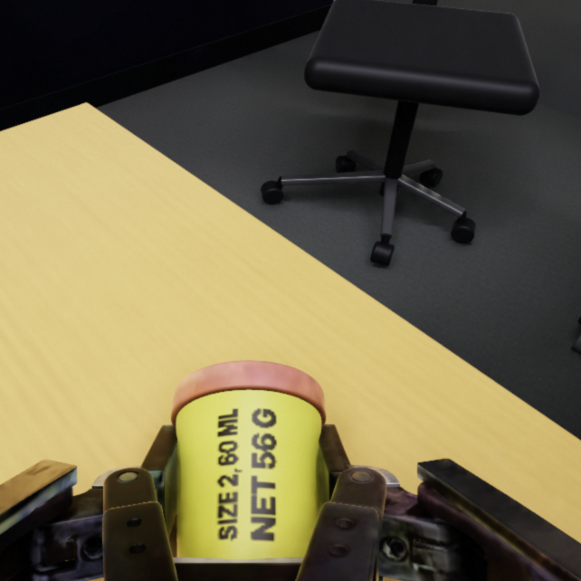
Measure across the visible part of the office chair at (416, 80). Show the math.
True size: about 43.9 cm
Edges: (313, 46), (517, 115)
Size in the image = sqrt((517 - 313)^2 + (115 - 46)^2) = 215 px
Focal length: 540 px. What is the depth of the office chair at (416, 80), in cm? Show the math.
Depth = focal length * true size / size in the image = 540 * 43.9 / 215 = 110.3 cm
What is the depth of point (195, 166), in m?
1.690
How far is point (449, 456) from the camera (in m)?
0.197
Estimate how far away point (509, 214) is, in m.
1.542
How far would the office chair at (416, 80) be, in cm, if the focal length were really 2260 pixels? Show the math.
Depth = focal length * true size / size in the image = 2260 * 43.9 / 215 = 461.5 cm
